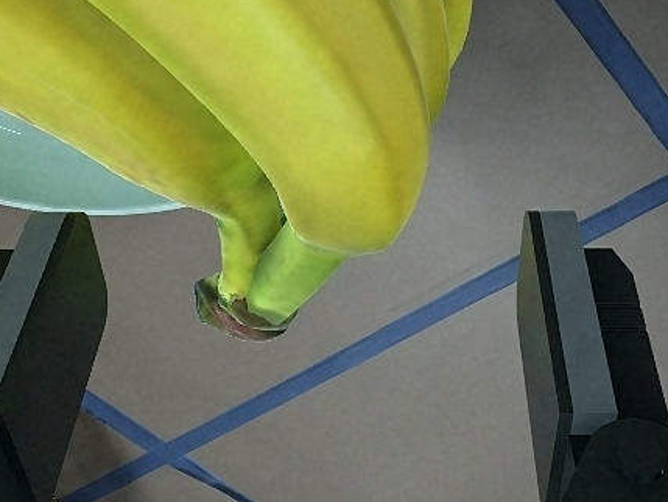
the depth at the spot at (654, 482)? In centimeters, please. approximately 10.9 cm
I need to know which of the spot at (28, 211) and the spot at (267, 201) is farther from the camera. the spot at (28, 211)
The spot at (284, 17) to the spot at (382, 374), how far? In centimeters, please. approximately 25.6 cm
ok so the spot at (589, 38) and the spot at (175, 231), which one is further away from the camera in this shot the spot at (175, 231)
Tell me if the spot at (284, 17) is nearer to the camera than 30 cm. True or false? true
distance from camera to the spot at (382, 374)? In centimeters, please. approximately 39.3 cm
